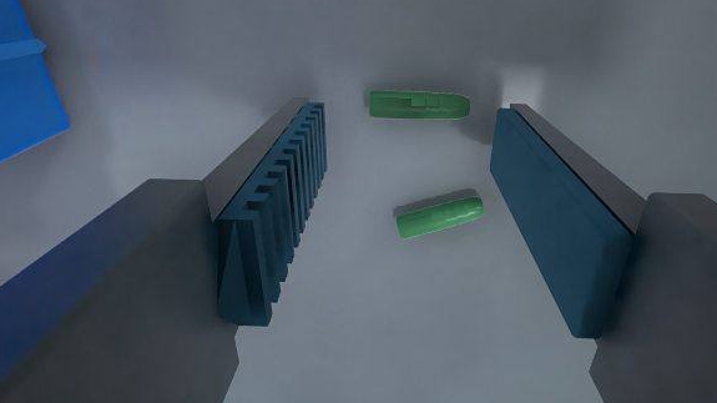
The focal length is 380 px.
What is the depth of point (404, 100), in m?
0.090
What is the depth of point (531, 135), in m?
0.070
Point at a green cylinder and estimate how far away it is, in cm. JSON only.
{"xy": [395, 101], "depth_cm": 9.0}
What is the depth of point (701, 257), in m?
0.032
